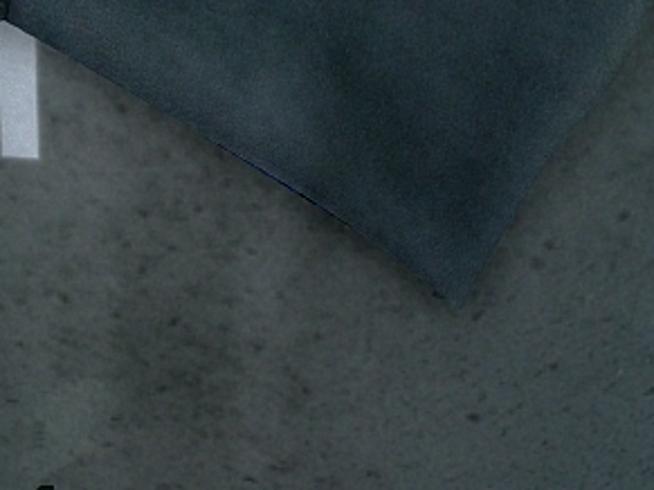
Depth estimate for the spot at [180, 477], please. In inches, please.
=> 8.7 in.
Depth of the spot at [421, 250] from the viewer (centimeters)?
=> The camera is 19.2 cm from the spot at [421, 250].
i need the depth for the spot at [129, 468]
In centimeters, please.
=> I'd estimate 21.8 cm.
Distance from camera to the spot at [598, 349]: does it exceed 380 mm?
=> No
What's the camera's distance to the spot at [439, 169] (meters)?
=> Around 0.181 m.
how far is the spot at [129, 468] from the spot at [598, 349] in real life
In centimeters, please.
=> roughly 14.5 cm
